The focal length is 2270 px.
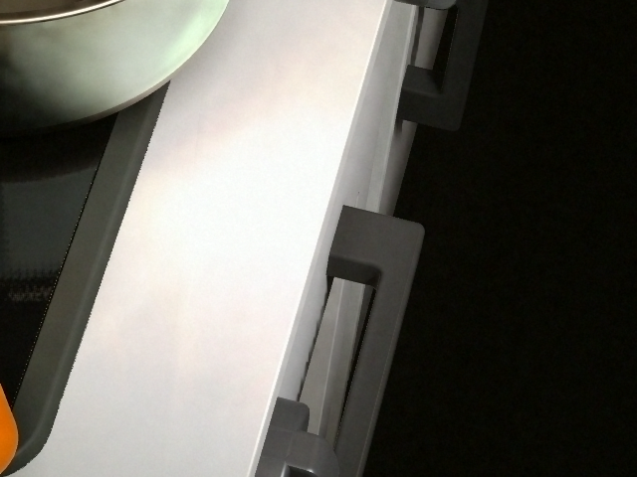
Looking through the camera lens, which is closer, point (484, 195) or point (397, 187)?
point (397, 187)

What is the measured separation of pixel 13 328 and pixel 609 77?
814 mm

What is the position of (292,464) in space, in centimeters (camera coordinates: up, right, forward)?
(-5.1, -0.6, 51.3)

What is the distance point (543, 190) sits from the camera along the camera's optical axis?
3.932 feet

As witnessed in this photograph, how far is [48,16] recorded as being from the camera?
45.0cm

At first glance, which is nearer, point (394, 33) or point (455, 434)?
point (394, 33)

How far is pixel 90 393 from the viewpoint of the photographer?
0.468 metres

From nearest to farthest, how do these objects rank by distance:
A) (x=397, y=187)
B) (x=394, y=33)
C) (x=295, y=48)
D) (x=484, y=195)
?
1. (x=295, y=48)
2. (x=394, y=33)
3. (x=397, y=187)
4. (x=484, y=195)

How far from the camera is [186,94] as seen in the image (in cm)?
51.3

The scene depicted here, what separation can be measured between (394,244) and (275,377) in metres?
0.230

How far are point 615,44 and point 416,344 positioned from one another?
23.2 cm

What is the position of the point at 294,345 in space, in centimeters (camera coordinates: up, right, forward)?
(-3.0, -0.7, 63.7)

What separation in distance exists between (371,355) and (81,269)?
0.209 m

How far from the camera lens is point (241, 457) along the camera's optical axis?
1.516 feet

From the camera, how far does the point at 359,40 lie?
1.727ft

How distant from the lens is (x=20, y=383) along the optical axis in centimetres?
46.3

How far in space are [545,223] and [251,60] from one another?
0.680 meters

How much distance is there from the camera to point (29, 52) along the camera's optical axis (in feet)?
1.523

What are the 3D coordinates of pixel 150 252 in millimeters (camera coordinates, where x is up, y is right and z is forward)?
(-3, -36, 488)

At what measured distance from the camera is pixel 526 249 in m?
1.176

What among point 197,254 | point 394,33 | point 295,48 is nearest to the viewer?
point 197,254

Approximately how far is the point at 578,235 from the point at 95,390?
739 mm

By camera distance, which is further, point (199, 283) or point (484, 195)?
point (484, 195)
